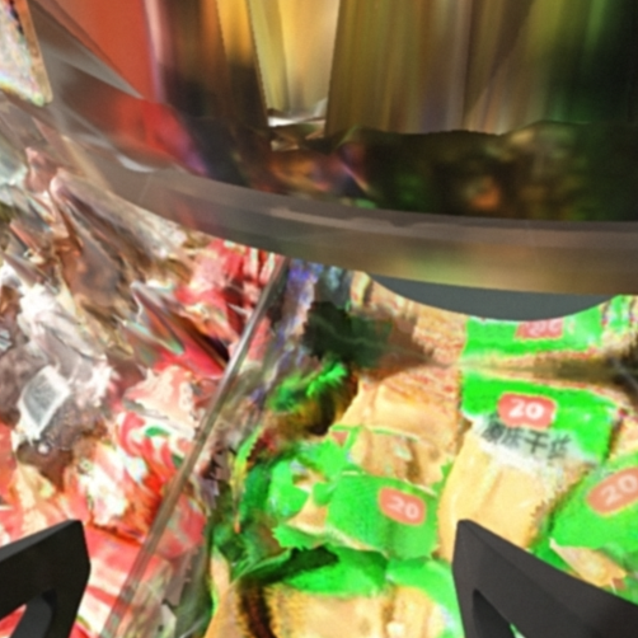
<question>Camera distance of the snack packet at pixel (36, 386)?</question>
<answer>262 mm</answer>
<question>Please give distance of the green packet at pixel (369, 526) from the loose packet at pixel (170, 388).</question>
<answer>113 mm</answer>
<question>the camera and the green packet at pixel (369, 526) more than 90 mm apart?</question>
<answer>yes</answer>
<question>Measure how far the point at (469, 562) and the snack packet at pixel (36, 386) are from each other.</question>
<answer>240 mm</answer>
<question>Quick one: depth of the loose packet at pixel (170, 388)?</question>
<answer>247 mm</answer>
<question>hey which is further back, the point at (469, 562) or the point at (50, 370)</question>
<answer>the point at (50, 370)</answer>
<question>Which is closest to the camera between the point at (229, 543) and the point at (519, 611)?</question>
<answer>the point at (519, 611)</answer>
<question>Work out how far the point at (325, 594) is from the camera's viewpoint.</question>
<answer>221 mm</answer>
